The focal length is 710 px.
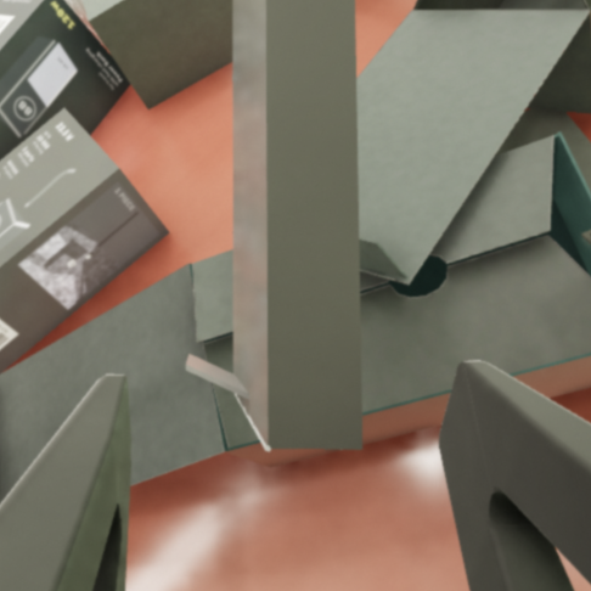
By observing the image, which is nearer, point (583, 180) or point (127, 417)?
point (127, 417)

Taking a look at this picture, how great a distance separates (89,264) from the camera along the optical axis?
1.508 feet

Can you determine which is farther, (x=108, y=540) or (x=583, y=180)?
(x=583, y=180)

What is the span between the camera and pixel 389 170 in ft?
1.08

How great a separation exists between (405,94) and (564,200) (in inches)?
3.51

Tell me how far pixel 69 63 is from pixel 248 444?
0.39m

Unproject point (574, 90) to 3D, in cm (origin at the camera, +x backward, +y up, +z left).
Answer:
(-39.7, 10.9, -14.4)

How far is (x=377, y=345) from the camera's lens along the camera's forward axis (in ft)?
1.00

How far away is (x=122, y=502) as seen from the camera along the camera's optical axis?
0.08m

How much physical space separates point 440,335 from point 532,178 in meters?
0.07

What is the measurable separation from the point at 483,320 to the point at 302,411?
21.8cm

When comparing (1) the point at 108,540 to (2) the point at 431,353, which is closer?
(1) the point at 108,540

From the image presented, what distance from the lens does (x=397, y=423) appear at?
33.2 cm

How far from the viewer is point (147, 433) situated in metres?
0.34

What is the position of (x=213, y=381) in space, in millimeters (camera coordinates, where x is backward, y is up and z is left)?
(-122, -15, 14)

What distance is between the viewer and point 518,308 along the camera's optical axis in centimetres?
29.6

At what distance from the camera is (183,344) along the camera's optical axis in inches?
13.31
